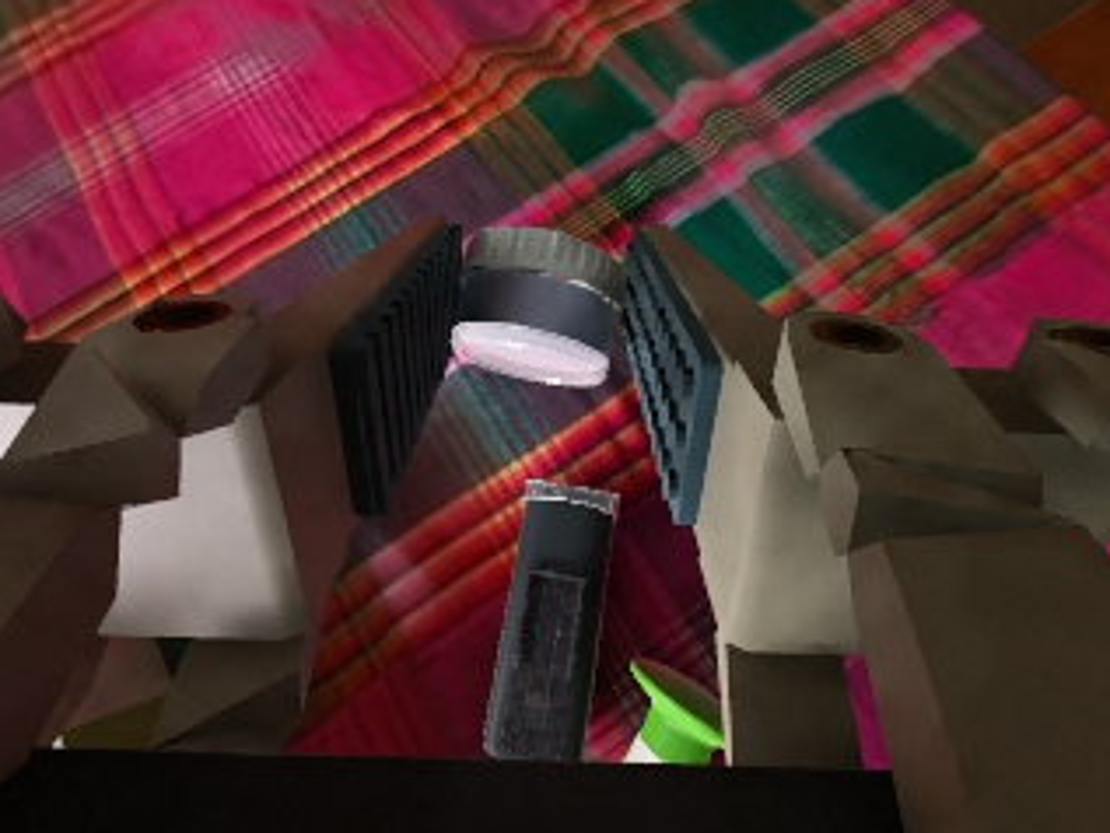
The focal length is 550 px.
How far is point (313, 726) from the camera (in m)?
0.16
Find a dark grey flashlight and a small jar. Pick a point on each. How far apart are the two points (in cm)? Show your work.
Dark grey flashlight: at (555, 684), depth ≈ 14.0 cm
Small jar: at (544, 313), depth ≈ 8.2 cm
Difference across the image ≈ 8.9 cm
Depth difference = 14.0 - 8.2 = 5.8 cm
Distance = √(difference across the image² + depth difference²) = √(8.9² + 5.8²) = 10.6 cm
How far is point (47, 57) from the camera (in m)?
0.25
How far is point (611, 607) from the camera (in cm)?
16.4
